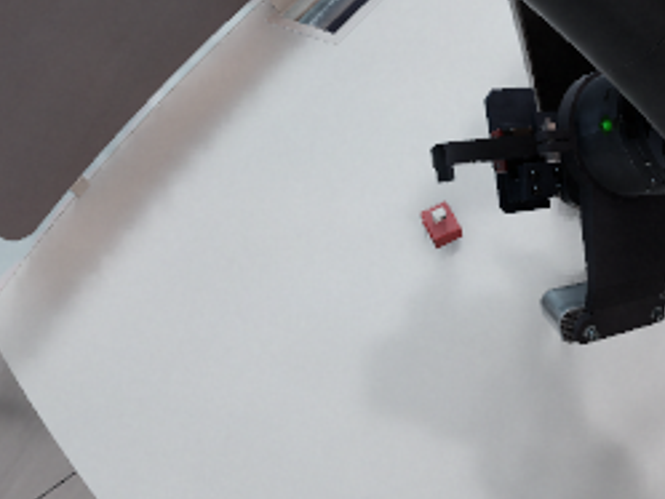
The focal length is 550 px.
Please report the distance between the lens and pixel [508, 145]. 23.6 cm
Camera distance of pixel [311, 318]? 44.1 cm
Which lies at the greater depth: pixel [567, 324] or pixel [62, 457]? Pixel [62, 457]
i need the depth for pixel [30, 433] 135.3 cm
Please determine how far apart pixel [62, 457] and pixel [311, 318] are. 121.6 cm
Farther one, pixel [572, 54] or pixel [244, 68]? Pixel [244, 68]
